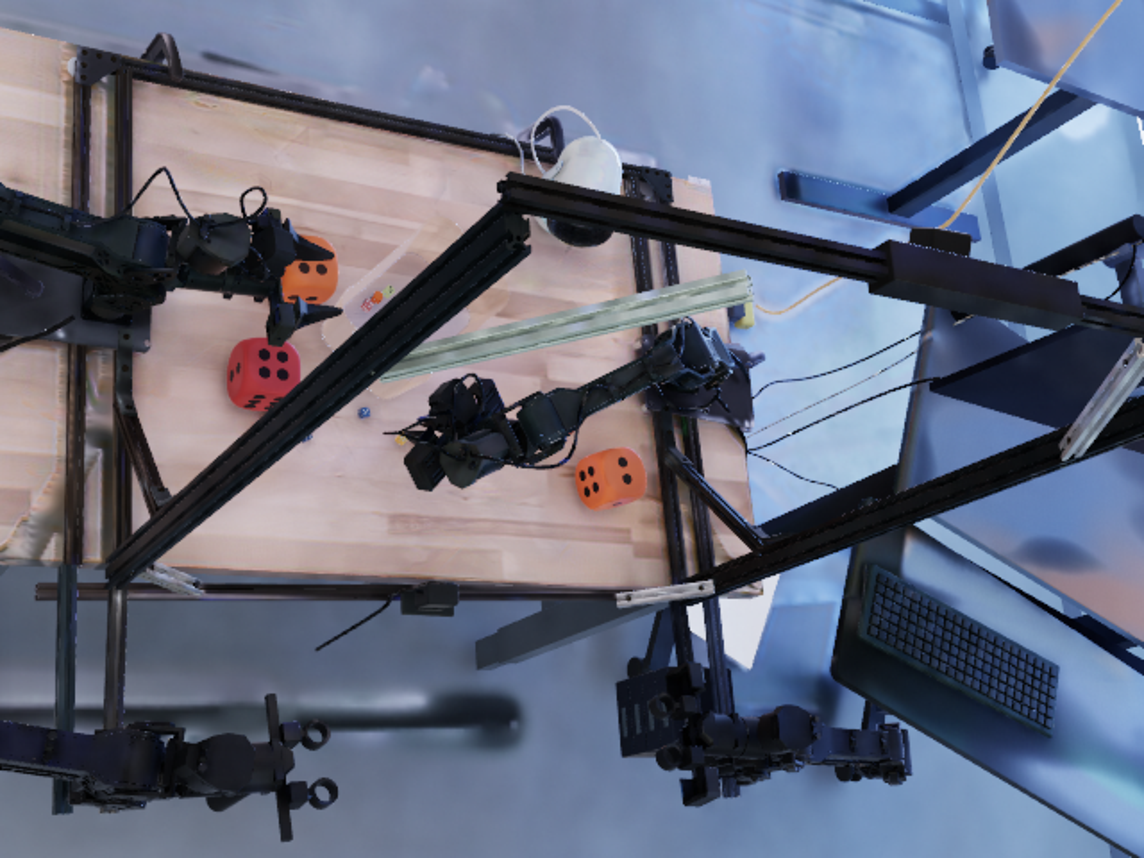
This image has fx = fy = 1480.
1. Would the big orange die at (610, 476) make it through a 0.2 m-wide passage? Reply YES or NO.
YES
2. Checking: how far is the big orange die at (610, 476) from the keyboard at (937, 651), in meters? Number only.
0.67
